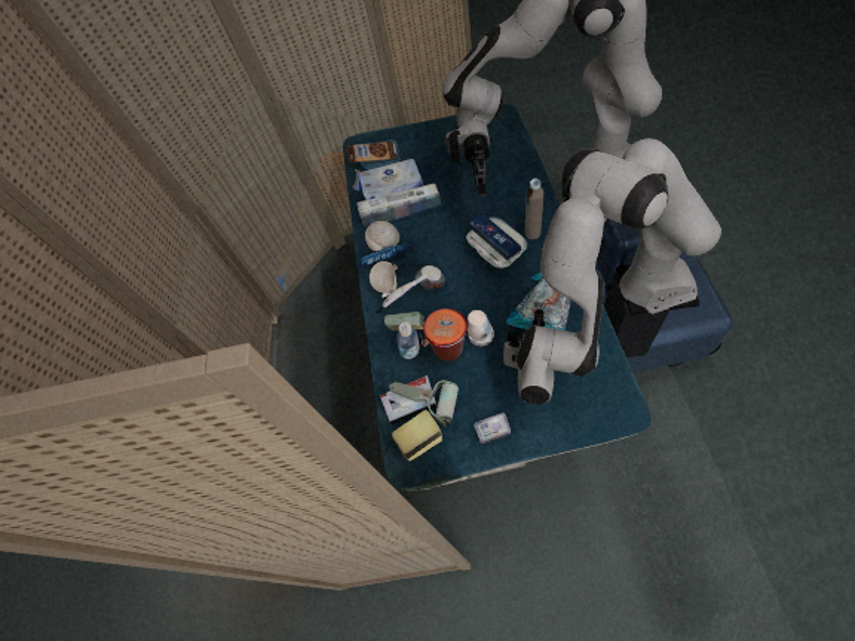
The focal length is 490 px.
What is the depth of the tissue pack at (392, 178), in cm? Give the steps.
Physical size ~ 22.9 cm
Edge pixels: (353, 186), (419, 173)
Size in the image = sqrt((419 - 353)**2 + (186 - 173)**2) = 67 px
Distance = focal length * physical size / size in the image = 490 * 22.9 / 67 = 167.5 cm
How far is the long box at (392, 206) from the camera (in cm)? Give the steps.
Physical size ~ 27.3 cm
Edge pixels: (360, 215), (439, 195)
Size in the image = sqrt((439 - 360)**2 + (215 - 195)**2) = 81 px
Distance = focal length * physical size / size in the image = 490 * 27.3 / 81 = 165.1 cm
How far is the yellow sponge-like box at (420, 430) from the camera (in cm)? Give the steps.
Physical size ~ 10.8 cm
Edge pixels: (399, 446), (434, 421)
Size in the image = sqrt((434 - 399)**2 + (446 - 421)**2) = 43 px
Distance = focal length * physical size / size in the image = 490 * 10.8 / 43 = 123.1 cm
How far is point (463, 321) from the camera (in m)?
1.35
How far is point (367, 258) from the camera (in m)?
1.61
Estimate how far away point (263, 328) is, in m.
2.26
